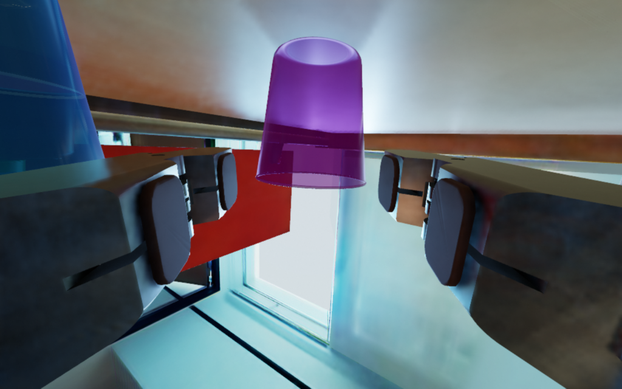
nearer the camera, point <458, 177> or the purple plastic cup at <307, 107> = point <458, 177>
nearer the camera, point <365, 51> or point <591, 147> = point <365, 51>
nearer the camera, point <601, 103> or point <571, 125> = point <601, 103>
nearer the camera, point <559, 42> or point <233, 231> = point <559, 42>
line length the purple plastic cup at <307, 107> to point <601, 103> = 33.4 cm
